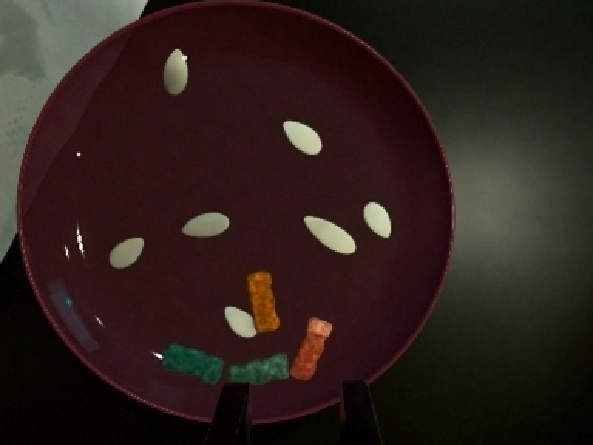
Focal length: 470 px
The orange sweet at 258,297 and the green sweet at 278,366: distance (mm)? Answer: 36
Give the depth of the orange sweet at 258,297 relative to the camera. [mm] Answer: 222
So how far is the spot at pixel 263,278 from the pumpkin seed at 207,223 (mm)? Answer: 36
So how far is the spot at pixel 39,382 from the spot at pixel 104,436 (mm)? Answer: 43
How far is the pumpkin seed at 207,223 from me, looking through this camera (mm)? Answer: 218
Looking at this photo, what's the depth of the green sweet at 278,366 (mm)? Answer: 227
Is the spot at pixel 104,436 nearer than 200 mm to the camera or not? Return a boolean. Answer: false
